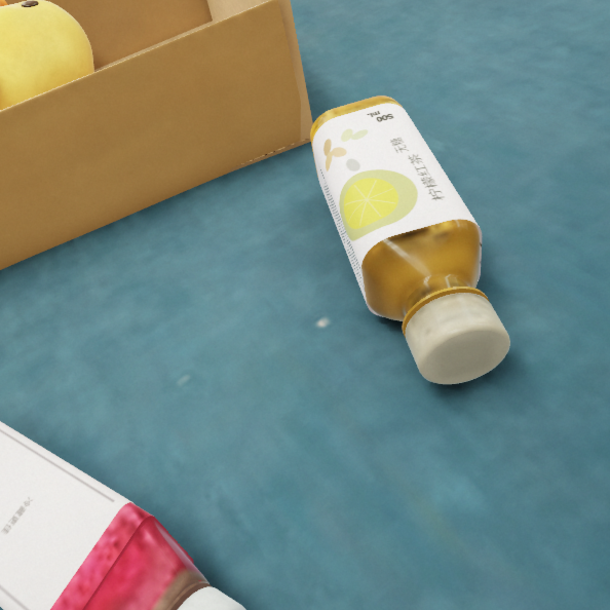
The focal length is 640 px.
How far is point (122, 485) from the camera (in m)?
0.32
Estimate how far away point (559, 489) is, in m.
0.26
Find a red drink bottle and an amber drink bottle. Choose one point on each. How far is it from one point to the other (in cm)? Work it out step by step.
Red drink bottle: pixel (37, 503), depth ≈ 25.5 cm
Amber drink bottle: pixel (409, 226), depth ≈ 30.1 cm
Gap in the image plane ≈ 19.7 cm
Depth gap = 30.1 − 25.5 = 4.6 cm
Total distance = √(gap in the image plane² + depth gap²) = √(19.7² + 4.6²) = 20.2 cm
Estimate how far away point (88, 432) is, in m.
0.34
